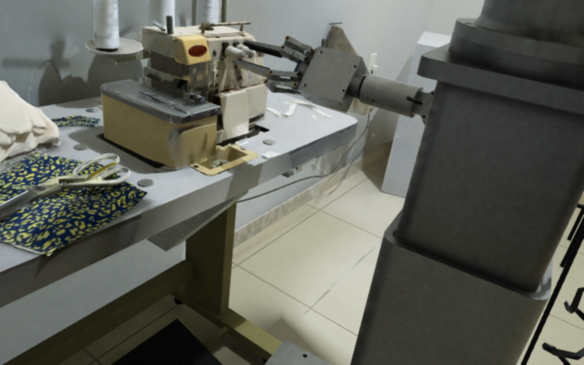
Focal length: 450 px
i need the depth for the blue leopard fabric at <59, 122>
Roughly 88.9cm.
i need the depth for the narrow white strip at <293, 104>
Roughly 119.3cm.
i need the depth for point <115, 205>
Roughly 64.4cm.
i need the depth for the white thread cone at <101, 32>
Roughly 93.5cm.
